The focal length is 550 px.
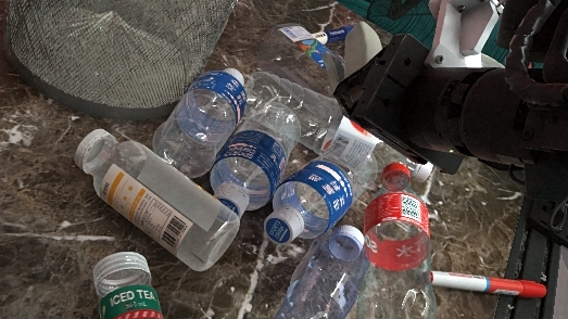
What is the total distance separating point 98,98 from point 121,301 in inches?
10.14

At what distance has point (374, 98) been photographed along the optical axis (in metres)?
0.393

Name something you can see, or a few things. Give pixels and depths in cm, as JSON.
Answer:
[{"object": "clear bluish plastic bottle", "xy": [342, 271], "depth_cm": 44.7}]

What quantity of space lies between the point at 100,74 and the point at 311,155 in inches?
10.10

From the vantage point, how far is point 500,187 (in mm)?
773

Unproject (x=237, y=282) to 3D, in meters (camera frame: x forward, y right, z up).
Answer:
(0.467, -0.040, -0.106)

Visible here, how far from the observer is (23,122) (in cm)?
51.0

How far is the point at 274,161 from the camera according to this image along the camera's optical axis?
0.519 metres

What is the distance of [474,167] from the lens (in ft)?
2.581

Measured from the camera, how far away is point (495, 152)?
13.50 inches

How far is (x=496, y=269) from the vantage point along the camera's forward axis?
2.066 feet

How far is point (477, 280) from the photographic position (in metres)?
0.574

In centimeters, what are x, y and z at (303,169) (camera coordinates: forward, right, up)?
(53.2, 1.7, -1.1)

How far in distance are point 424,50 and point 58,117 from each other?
345 millimetres
